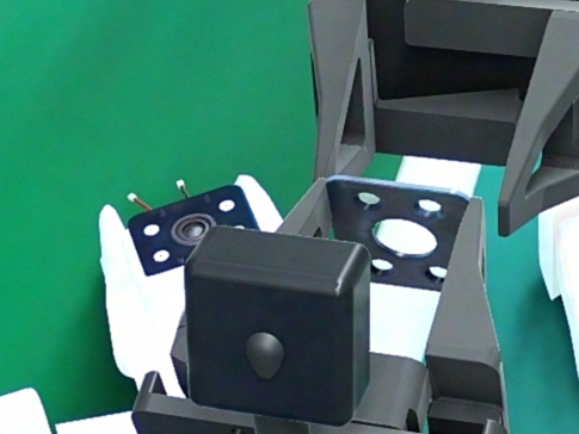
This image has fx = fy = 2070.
what is distance of point column 248, row 78 to the camera
Give it in millimetres.
Answer:
Looks like 1173 mm.
Give the depth of point column 441, row 281 relative to the camera. Give it in millimetres.
Answer:
The camera is 652 mm from point column 441, row 281.
i need the depth for point column 426, row 64
Give it in millimetres.
Answer:
It's roughly 749 mm from the lens.
How far away does point column 382, row 23 sit from the point where this was shot, in millimetres?
Answer:
Estimated at 743 mm.
